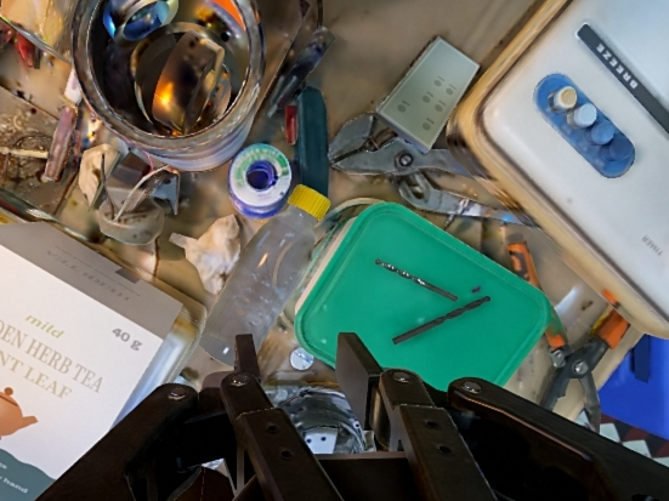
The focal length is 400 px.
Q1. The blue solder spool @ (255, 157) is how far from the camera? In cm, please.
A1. It's about 31.5cm away.

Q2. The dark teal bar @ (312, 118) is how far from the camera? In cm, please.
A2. It's about 34.7cm away.

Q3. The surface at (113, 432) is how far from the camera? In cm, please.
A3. It's about 8.2cm away.

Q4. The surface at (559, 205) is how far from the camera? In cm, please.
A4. It's about 35.9cm away.

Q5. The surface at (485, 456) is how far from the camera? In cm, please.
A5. It's about 13.1cm away.

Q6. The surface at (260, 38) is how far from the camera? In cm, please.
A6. It's about 21.0cm away.

